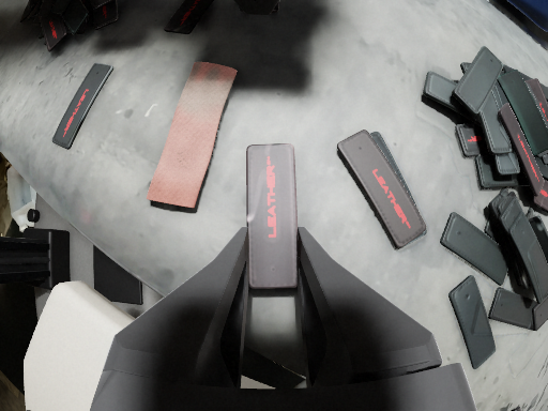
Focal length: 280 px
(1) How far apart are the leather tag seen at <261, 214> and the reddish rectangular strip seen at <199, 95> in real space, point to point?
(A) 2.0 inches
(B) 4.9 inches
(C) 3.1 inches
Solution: C
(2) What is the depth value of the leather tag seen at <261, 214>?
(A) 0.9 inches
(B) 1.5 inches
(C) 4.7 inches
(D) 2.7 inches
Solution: C
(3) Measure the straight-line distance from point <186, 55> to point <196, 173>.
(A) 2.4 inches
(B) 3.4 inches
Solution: B
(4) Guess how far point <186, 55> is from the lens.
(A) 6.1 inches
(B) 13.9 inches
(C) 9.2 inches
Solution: A
